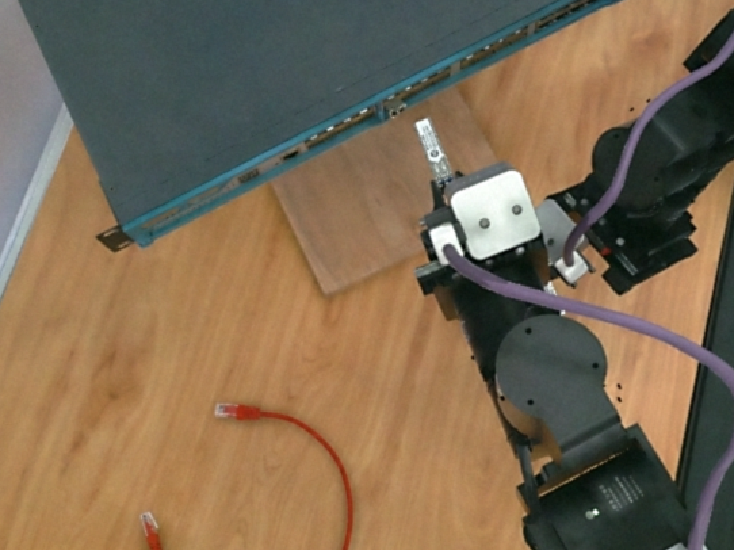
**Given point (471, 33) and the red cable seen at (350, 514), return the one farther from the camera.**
the red cable seen at (350, 514)

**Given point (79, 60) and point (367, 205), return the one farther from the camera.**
point (367, 205)

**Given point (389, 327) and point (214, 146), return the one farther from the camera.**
point (389, 327)

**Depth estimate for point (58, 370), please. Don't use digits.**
one thousand twenty-seven millimetres

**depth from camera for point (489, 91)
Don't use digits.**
one thousand sixty-nine millimetres

